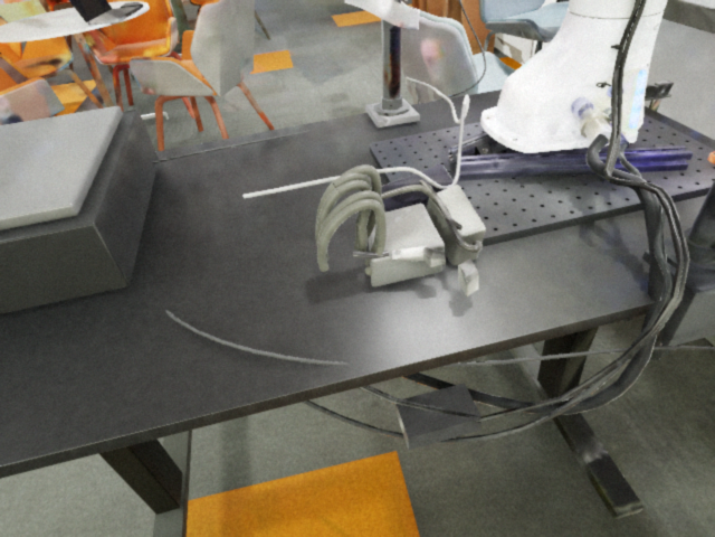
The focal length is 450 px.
What's the range from the camera to the white cable @ (390, 170) (centimetres)?
=> Approximately 55.9 centimeters.
What's the range from the camera to the point at (532, 391) (centimetres)?
=> Approximately 136.0 centimeters.
What's the range from the camera to the point at (613, 357) (centimetres)?
=> Approximately 142.4 centimeters.
What's the range from the camera to the point at (91, 299) (centimetres)?
=> Approximately 53.7 centimeters.
What's the range from the camera to the point at (684, 403) (centimetres)?
=> Approximately 128.5 centimeters.
What's the range from the camera to the point at (419, 399) (centimetres)?
=> Approximately 54.7 centimeters.
